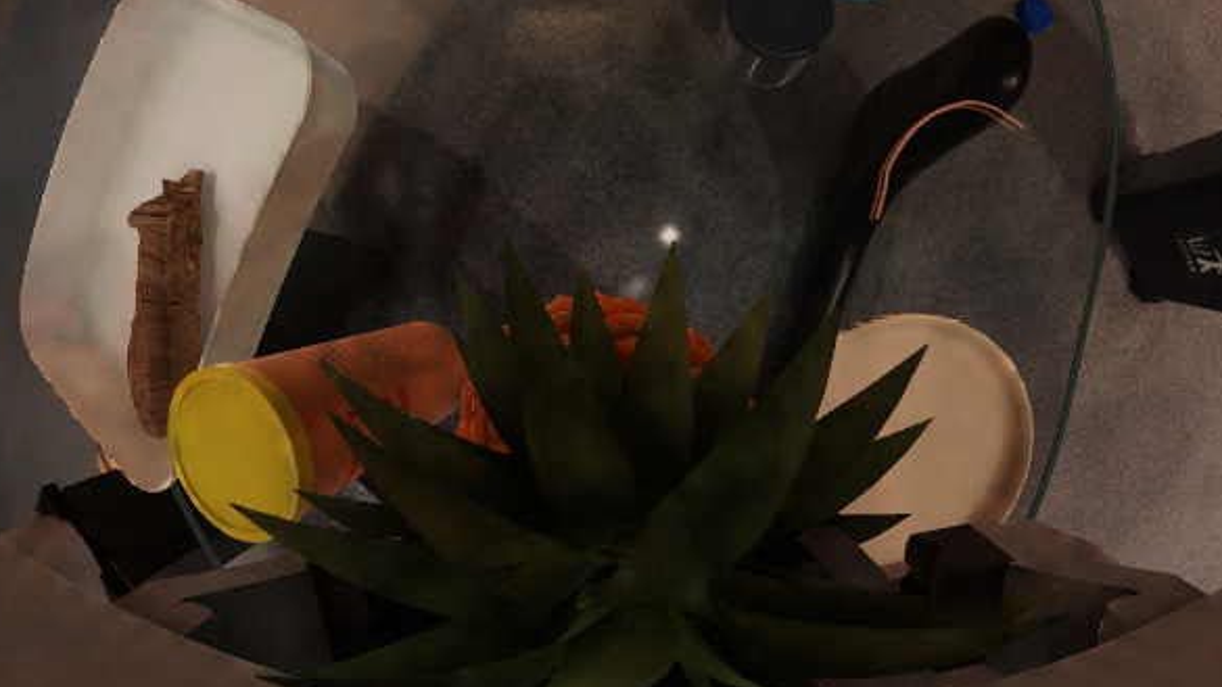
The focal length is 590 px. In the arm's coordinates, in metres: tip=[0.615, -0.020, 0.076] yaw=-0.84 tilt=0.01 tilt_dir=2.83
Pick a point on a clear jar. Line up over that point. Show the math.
Clear jar: pixel (761, 28)
Spot straight below the gripper: (661, 528)
Offset right in the picture ≈ 0.055 m
Offset up in the picture ≈ 0.172 m
Picture right, in the arm's axes = (cos(yaw), sin(yaw)) = (cos(-0.84), sin(-0.84)) = (0.667, -0.745)
Picture up, in the arm's axes = (-sin(yaw), cos(yaw)) = (0.745, 0.667)
Move = offset right × picture right + offset up × picture up = 0.055 × (0.667, -0.745) + 0.172 × (0.745, 0.667) = (0.165, 0.074) m
Target = tip + move = (0.615, -0.020) + (0.165, 0.074) = (0.780, 0.054) m
Length of the move = √(0.165² + 0.074²) = 0.181 m
Lined up before moving (within 0.02 m)? 0.181 ≥ 0.02, so no
